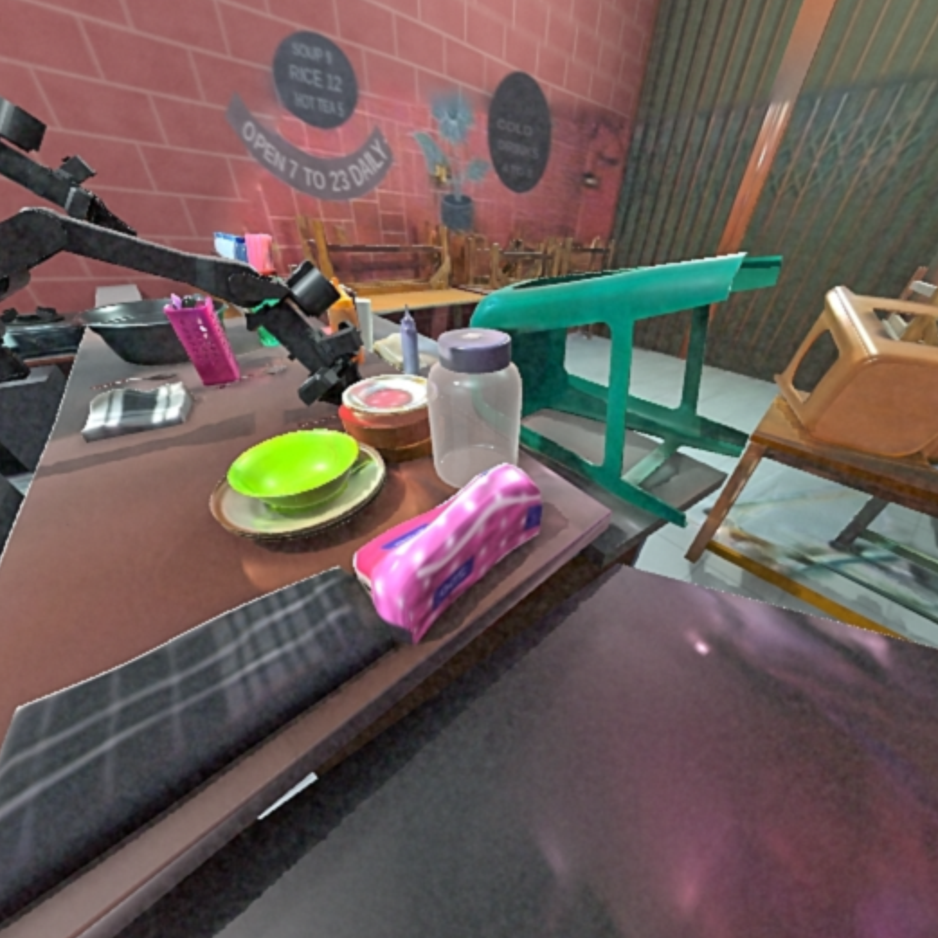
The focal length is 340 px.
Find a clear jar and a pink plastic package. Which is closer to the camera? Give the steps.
Clear jar: at (470, 411), depth ≈ 41.2 cm
Pink plastic package: at (478, 521), depth ≈ 33.1 cm
Comparison: 33.1 < 41.2
Closer to the camera: pink plastic package
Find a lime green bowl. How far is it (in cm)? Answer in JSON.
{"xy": [332, 459], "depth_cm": 49.1}
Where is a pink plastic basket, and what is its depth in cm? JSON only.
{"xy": [231, 373], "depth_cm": 79.2}
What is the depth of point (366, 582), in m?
0.362
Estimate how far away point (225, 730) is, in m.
0.243
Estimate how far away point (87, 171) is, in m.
0.733
